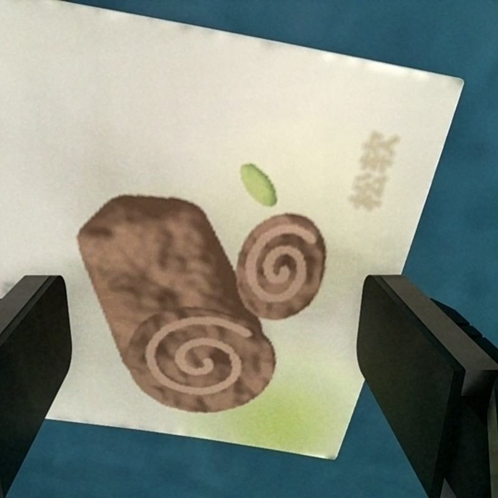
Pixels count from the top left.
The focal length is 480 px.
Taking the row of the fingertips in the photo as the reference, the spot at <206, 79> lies above it.
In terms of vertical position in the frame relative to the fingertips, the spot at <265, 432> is further down.
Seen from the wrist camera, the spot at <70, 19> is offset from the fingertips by 0.029 metres left.
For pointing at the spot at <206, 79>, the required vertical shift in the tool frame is up.
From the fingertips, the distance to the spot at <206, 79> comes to 0.050 metres.
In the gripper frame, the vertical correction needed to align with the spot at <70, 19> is 0.059 metres up.
